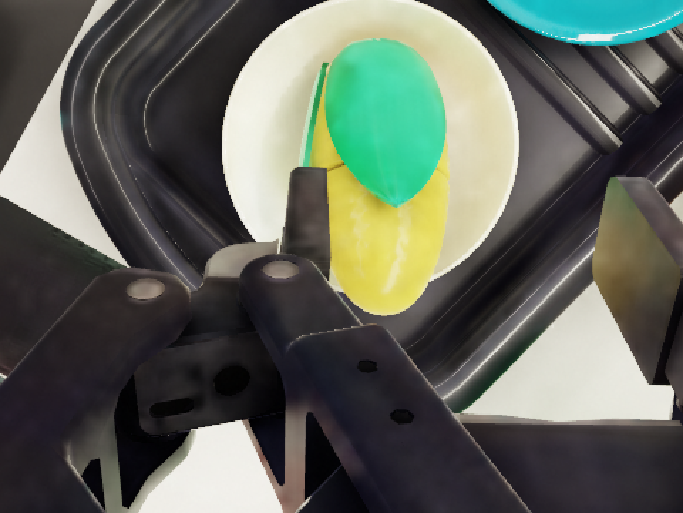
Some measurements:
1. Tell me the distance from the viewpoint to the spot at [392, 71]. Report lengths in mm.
roughly 239 mm
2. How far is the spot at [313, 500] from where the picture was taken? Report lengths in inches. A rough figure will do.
roughly 4 in
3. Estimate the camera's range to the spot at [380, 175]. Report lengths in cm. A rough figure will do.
roughly 22 cm
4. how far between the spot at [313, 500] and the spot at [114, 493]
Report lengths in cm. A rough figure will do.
roughly 3 cm
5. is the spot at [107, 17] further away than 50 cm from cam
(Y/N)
N
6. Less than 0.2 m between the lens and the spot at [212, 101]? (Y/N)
N
